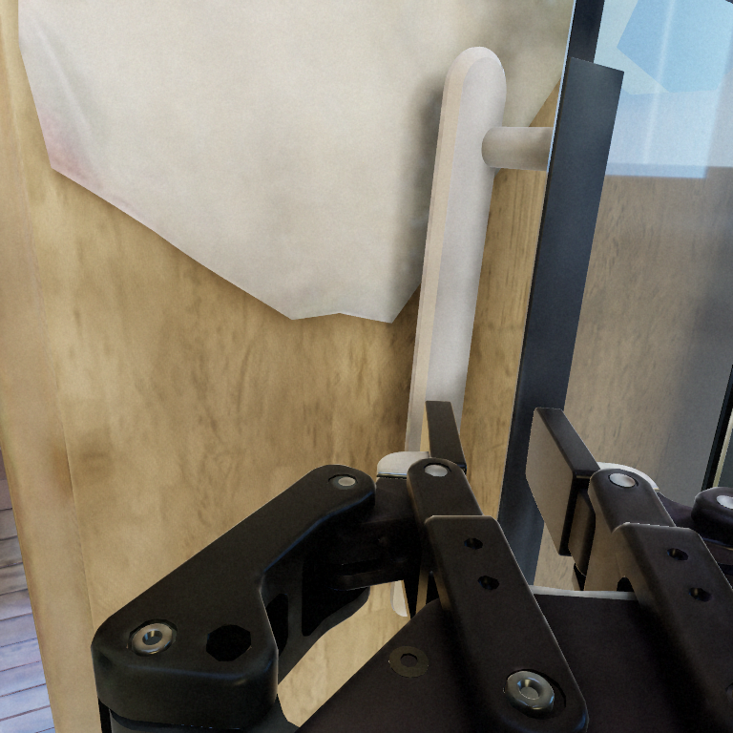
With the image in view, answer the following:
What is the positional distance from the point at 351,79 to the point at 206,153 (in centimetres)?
5.2

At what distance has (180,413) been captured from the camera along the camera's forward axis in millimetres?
214

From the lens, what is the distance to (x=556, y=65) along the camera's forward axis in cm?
22.6

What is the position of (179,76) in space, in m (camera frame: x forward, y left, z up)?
(0.178, 0.053, 0.083)

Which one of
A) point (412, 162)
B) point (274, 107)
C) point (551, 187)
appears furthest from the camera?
point (412, 162)

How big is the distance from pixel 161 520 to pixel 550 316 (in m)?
0.15

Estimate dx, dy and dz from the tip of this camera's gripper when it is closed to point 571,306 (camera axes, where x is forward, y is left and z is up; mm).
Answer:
(18, -29, 38)

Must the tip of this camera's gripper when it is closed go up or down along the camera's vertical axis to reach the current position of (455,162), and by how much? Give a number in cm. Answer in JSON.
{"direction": "up", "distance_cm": 8.1}

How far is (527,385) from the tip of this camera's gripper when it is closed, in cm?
2.6

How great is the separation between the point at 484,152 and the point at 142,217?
106 millimetres

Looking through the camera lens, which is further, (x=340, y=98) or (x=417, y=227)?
(x=417, y=227)

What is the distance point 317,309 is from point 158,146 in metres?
0.07

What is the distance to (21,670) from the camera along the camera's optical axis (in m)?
1.21

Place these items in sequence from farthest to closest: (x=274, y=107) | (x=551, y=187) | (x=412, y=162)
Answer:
(x=412, y=162) → (x=274, y=107) → (x=551, y=187)

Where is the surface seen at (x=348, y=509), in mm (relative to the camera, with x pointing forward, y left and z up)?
(112, 3, -26)

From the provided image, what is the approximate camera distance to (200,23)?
0.576 ft

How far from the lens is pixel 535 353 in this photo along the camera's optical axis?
0.18 metres

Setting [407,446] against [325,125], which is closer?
[325,125]

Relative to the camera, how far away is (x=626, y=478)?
124 millimetres

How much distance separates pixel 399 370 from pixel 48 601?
0.15 meters

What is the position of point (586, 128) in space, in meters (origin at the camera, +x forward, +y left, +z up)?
(0.169, -0.060, 0.065)

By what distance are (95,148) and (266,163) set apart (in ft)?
0.16

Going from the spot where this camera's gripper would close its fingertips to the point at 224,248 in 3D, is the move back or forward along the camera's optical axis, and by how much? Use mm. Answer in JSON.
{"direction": "forward", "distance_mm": 27}

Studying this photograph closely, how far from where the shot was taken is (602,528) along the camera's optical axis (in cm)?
11.4

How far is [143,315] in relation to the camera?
0.20 m

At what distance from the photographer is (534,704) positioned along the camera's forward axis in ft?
0.22

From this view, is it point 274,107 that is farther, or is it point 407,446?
point 407,446
